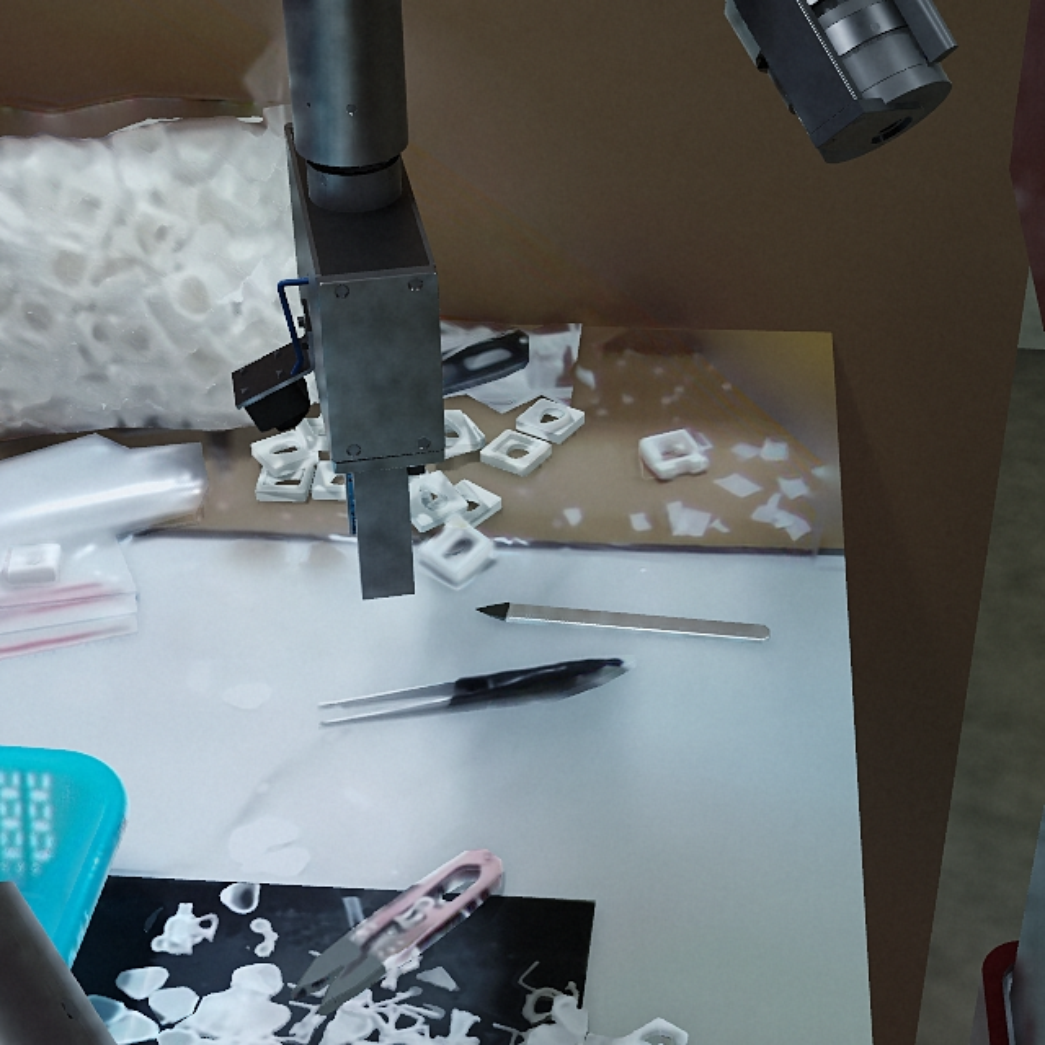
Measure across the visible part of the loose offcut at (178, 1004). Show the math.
True size: about 1.7 cm
Edge pixels: (151, 1008), (195, 1002)
Size in the image = sqrt((195 - 151)^2 + (1008 - 1002)^2) = 44 px
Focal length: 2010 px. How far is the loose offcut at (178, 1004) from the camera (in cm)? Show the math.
Depth = focal length * true size / size in the image = 2010 * 1.7 / 44 = 77.7 cm
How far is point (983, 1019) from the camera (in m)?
0.67
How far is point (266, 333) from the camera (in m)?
1.07
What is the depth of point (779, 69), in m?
0.84
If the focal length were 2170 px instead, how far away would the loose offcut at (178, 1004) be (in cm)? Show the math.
Depth = focal length * true size / size in the image = 2170 * 1.7 / 44 = 83.8 cm
